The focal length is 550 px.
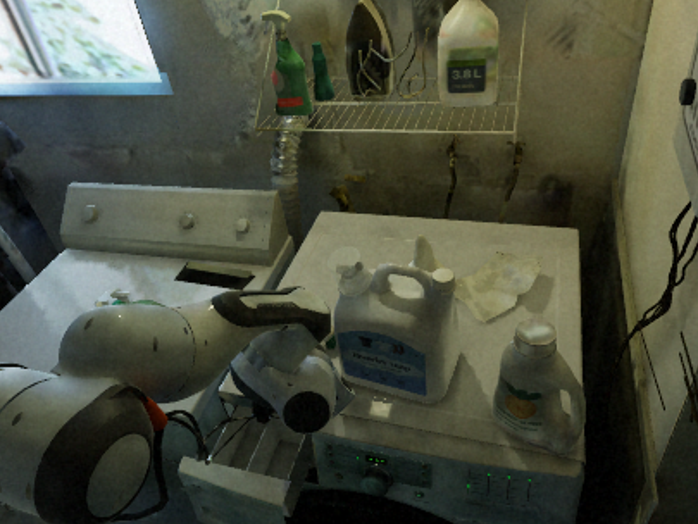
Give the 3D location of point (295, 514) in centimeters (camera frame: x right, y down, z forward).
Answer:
(-11.0, 51.7, 114.9)

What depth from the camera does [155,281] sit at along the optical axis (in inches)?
61.56

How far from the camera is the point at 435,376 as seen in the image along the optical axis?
3.238 feet

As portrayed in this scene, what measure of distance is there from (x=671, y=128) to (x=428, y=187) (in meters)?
0.836

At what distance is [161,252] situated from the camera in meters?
1.642

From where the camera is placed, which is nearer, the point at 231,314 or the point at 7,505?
the point at 7,505

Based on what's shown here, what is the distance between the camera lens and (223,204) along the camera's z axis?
157.4cm

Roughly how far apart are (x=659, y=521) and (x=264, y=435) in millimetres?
732

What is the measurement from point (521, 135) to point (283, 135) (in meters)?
0.688

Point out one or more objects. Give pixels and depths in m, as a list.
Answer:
- crumpled cloth (504,280): 1.226 m
- white detergent bottle (529,404): 0.890 m
- clothes iron (369,69): 1.396 m
- large white detergent jug (390,323): 0.942 m
- dark green bottle (324,93): 1.476 m

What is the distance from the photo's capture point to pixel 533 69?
4.721ft

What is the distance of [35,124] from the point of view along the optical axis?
210.2 cm

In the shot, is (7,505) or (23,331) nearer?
(7,505)

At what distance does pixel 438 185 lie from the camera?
175.5cm

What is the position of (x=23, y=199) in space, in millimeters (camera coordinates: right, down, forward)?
(-1288, -249, 2148)

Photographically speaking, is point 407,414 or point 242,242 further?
point 242,242

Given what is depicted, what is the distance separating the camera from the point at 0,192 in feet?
6.735

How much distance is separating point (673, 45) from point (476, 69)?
402 mm
